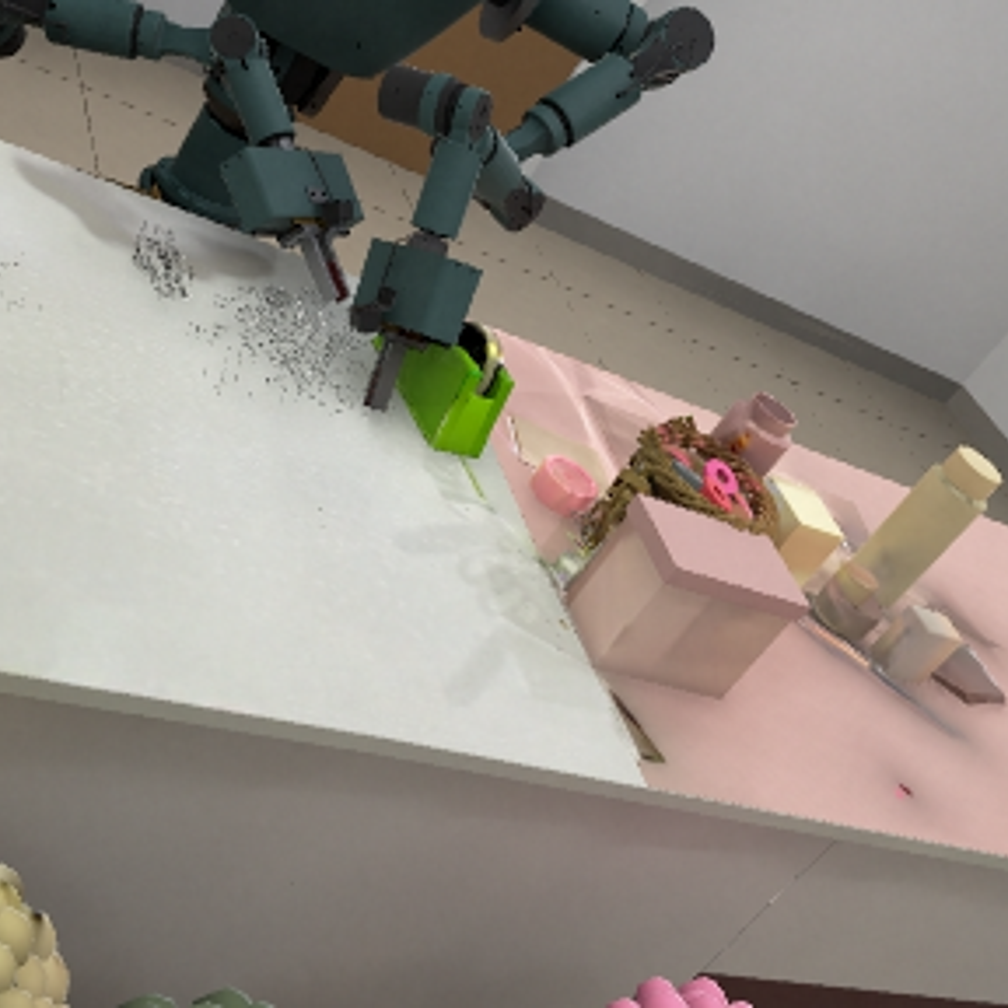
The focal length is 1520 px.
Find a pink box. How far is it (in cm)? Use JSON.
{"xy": [645, 645], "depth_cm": 132.8}
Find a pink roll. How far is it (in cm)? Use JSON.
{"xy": [565, 484], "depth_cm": 150.0}
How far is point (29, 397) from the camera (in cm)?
116.9
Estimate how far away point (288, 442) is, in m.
1.33
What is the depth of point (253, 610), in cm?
112.4
